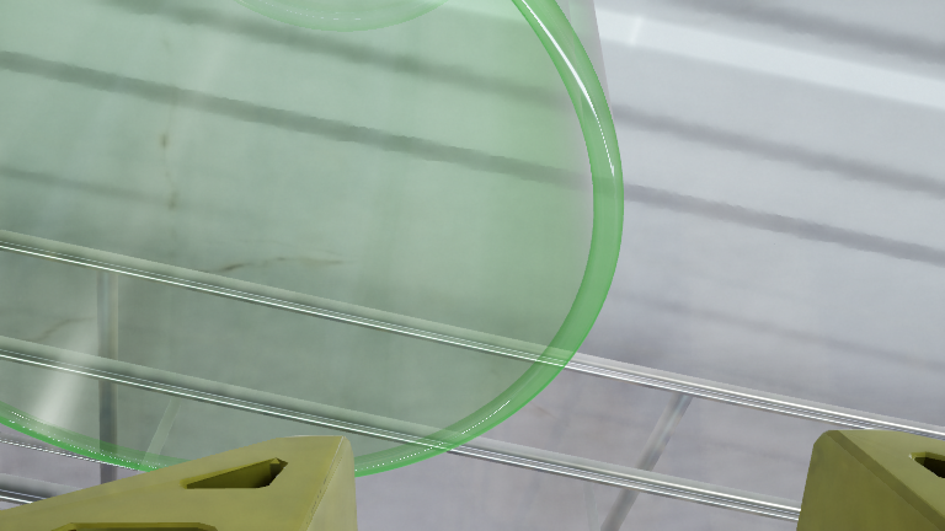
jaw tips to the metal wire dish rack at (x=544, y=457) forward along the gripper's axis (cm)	7.0
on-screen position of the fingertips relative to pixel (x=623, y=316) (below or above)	below
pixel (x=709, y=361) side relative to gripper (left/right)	right
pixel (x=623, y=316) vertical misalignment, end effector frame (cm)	6.5 down
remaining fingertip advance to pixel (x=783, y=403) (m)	0.094
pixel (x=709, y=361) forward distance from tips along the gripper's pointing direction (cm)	13.2
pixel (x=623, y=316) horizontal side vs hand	right
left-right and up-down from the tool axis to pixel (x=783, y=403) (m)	0.048 to the right, then 0.062 down
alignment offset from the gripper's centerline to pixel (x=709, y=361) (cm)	4.3 to the right, then 7.8 down
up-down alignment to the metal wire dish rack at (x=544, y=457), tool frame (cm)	5.6 down
